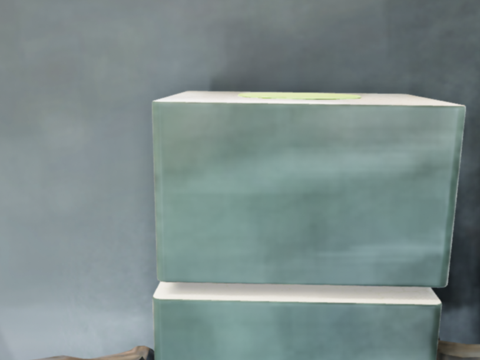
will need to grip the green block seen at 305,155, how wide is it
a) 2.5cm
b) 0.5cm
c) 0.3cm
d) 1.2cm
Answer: a
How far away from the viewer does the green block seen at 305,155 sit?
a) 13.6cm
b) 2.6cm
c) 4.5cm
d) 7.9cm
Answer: d
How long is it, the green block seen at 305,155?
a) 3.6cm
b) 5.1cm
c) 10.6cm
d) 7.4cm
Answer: a
